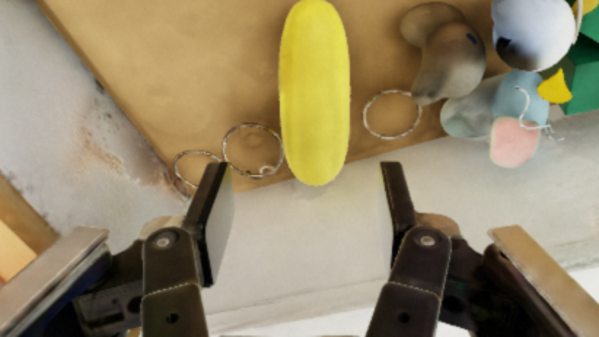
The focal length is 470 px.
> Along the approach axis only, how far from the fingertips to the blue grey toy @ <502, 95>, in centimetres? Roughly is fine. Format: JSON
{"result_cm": 5}
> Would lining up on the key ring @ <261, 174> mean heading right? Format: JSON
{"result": false}
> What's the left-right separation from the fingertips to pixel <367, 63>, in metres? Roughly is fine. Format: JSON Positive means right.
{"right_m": 0.03}
